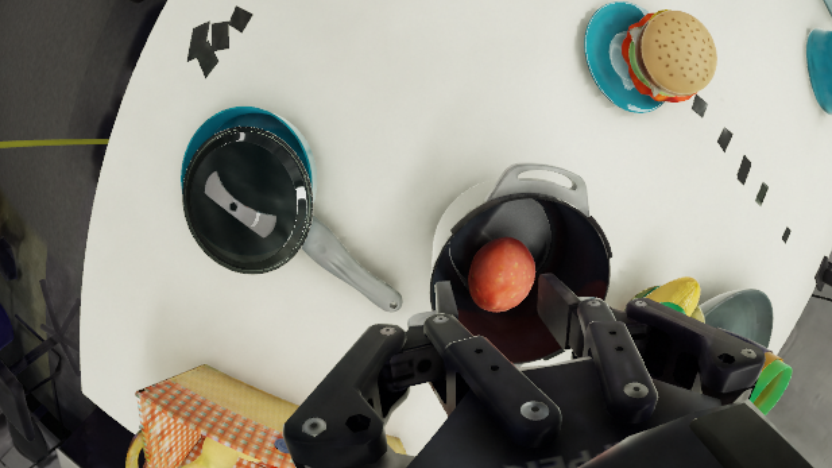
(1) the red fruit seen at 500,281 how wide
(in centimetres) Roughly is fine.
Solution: 5
